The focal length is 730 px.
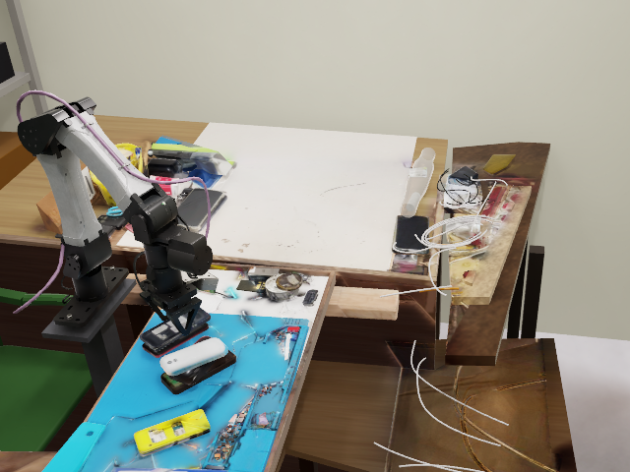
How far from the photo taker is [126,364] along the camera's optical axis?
1.412 meters

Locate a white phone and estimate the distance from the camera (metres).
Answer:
(171,365), 1.334 metres

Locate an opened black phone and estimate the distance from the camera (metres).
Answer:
(159, 341), 1.409 metres

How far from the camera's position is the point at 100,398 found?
133.4 cm

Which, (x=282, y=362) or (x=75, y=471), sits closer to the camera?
(x=75, y=471)

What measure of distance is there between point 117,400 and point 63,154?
0.458 m

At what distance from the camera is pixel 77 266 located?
1.455m

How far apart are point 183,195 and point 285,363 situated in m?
0.719

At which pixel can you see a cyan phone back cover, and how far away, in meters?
(72,449), 1.221 meters

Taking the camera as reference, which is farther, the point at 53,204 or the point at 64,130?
the point at 53,204

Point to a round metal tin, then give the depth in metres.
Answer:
(273, 292), 1.555 metres

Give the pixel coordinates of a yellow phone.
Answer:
(191, 420)

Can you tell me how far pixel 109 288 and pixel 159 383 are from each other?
29.6 centimetres

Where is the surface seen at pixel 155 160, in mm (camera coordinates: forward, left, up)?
(1955, 422, 199)

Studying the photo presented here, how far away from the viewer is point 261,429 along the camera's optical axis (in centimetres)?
123.4

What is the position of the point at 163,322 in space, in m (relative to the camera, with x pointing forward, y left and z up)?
(1.463, 0.299, -0.170)

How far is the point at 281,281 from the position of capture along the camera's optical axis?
5.154 ft

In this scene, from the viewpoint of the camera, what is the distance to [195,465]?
1182mm

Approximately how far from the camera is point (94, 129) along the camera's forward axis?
1.307 metres

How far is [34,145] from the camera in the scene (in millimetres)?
1328

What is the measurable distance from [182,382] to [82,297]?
0.333 meters

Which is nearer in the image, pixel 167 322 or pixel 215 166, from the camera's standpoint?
pixel 167 322
